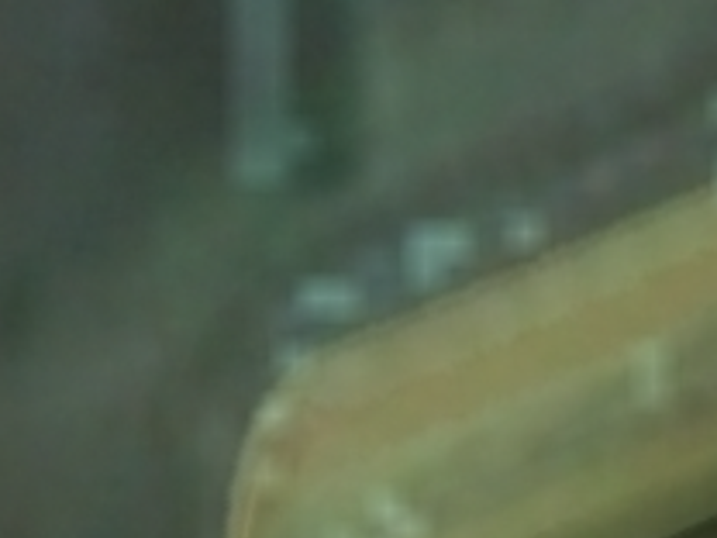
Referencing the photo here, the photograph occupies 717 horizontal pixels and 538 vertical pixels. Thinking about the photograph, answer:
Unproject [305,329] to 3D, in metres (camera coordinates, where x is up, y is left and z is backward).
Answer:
(-0.005, 0.004, -0.496)

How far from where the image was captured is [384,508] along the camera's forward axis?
53.5 cm

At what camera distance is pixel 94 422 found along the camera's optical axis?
48.7 centimetres

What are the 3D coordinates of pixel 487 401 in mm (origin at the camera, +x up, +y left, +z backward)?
(-11, -11, -531)

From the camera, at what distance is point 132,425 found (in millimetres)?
489

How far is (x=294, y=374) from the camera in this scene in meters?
0.50

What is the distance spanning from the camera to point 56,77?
1.545ft

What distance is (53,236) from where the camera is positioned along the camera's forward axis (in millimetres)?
477

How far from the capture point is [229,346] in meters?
0.49

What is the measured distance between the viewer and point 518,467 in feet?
1.78

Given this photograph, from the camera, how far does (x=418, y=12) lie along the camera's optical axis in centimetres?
48.6

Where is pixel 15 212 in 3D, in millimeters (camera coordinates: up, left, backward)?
(4, 26, -474)
